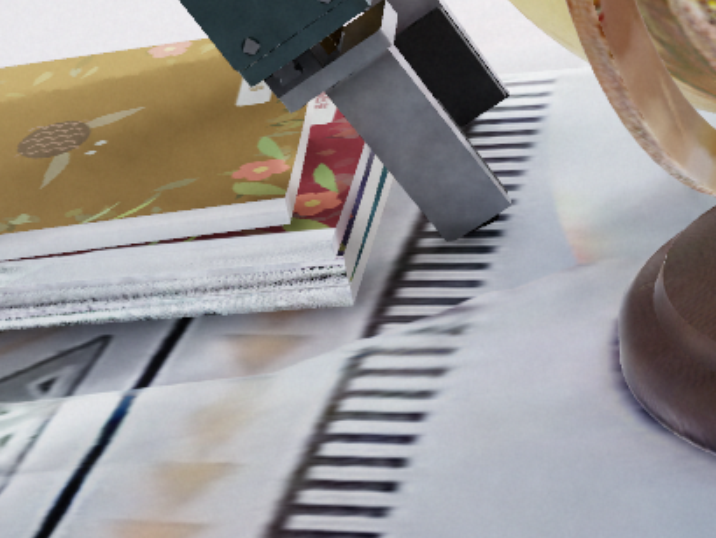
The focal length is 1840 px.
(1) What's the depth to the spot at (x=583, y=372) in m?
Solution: 0.499
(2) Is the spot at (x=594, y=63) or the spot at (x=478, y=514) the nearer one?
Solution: spot at (x=594, y=63)
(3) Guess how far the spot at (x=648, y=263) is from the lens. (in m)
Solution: 0.517
